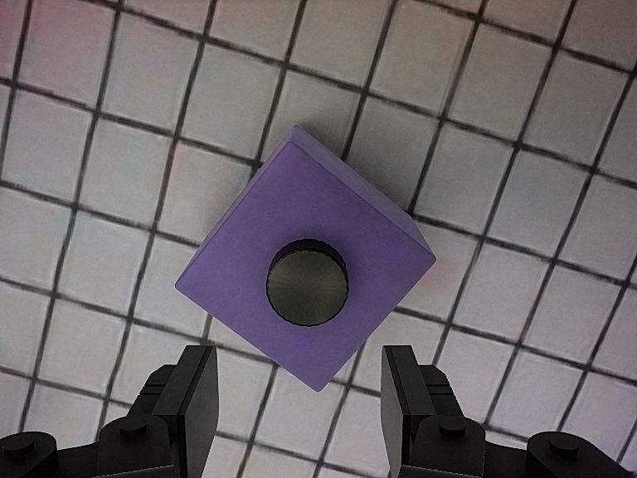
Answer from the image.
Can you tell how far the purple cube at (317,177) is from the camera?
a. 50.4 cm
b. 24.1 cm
b
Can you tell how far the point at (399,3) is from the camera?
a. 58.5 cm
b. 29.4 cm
b
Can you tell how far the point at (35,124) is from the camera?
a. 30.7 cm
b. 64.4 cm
a
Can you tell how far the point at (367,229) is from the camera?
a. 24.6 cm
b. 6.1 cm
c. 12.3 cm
a
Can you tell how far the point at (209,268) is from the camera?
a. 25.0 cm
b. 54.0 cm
a
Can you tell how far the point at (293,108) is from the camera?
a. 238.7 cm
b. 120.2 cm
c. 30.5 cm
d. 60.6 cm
c
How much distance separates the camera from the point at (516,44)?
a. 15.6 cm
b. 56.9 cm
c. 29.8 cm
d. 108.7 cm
c
